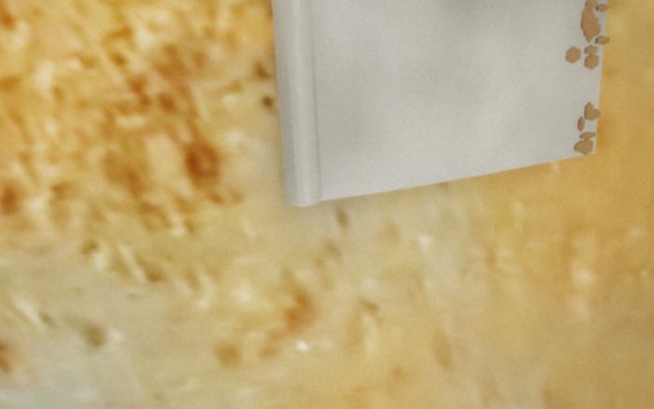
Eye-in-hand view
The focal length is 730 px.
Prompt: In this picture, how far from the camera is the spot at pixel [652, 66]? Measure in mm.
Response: About 201 millimetres

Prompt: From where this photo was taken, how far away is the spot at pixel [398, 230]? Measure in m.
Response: About 0.197 metres

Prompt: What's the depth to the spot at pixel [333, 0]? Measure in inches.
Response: About 6.5 inches

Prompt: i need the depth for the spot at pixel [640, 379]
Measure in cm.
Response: About 24.1 centimetres

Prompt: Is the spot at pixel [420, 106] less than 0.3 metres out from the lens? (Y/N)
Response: Y

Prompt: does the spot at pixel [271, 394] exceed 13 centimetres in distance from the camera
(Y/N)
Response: Y

